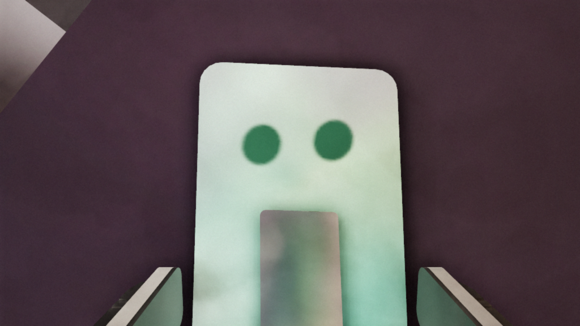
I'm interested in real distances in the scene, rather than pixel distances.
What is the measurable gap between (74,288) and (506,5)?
0.230m

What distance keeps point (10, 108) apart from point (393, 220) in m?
0.173

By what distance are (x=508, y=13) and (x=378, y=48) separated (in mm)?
64

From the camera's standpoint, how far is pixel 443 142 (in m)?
0.144

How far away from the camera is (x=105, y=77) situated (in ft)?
0.482

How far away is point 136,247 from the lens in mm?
138

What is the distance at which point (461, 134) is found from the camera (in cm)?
14.4

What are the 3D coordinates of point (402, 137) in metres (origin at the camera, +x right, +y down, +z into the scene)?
(0.050, -0.011, 0.144)

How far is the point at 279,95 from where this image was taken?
0.133m

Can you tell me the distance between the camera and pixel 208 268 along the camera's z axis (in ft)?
0.409

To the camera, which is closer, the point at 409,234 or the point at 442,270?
the point at 442,270

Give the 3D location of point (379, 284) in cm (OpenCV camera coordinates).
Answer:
(3.4, 4.7, 12.4)

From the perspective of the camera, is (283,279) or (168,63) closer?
(283,279)

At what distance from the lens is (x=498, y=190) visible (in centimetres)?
14.1

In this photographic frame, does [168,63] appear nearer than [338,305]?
No

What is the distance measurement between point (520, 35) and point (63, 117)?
0.695 feet

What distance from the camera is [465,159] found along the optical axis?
143 millimetres
